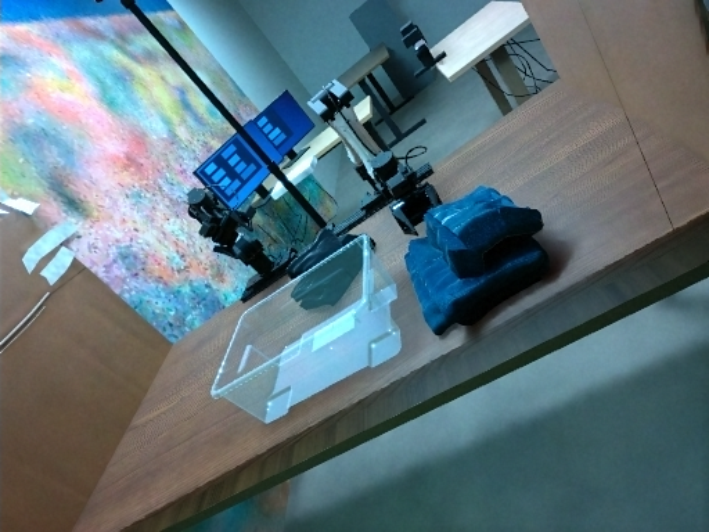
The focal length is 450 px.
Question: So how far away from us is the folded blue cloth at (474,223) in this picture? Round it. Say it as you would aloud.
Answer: Seventy-two centimetres

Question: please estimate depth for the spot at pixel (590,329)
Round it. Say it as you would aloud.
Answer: Sixty-three centimetres

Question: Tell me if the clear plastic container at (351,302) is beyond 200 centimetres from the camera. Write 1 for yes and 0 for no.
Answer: 0

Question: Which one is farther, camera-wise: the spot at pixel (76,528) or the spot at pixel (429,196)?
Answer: The spot at pixel (76,528)

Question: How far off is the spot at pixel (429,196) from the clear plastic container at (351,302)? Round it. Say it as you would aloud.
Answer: Thirty-one centimetres

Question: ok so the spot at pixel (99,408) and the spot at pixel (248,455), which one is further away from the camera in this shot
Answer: The spot at pixel (99,408)

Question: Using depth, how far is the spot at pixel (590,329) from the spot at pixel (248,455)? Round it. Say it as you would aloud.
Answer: Sixty-seven centimetres

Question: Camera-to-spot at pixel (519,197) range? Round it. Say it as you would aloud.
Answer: Ninety-six centimetres

